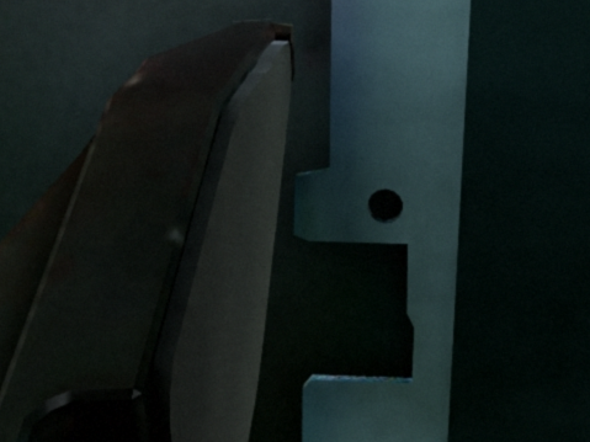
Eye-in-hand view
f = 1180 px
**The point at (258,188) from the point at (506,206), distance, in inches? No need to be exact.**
approximately 1 inch

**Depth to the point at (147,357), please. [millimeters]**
approximately 62 millimeters

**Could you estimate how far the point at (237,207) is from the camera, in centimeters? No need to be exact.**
approximately 8 centimeters

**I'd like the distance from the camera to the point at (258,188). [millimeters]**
approximately 90 millimeters

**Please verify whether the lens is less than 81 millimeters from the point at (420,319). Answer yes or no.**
no

